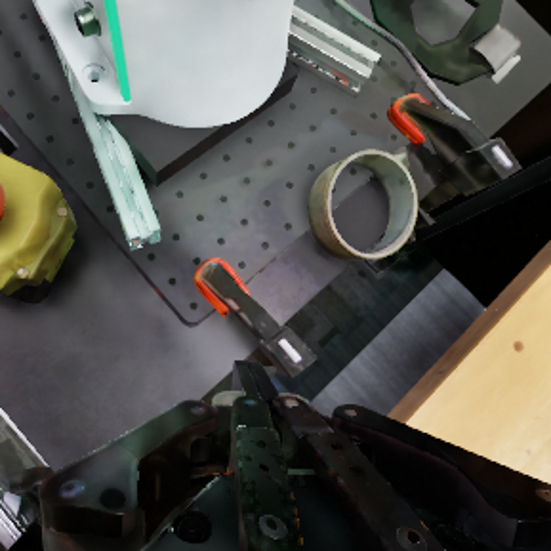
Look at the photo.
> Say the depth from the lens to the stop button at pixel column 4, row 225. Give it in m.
0.195 m
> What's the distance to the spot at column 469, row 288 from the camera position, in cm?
142.2 cm
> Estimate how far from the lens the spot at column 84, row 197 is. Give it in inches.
10.5 in
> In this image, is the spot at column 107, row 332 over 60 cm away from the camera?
no
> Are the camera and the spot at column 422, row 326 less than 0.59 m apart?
no
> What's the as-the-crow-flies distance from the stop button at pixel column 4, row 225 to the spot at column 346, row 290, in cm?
116.0 cm
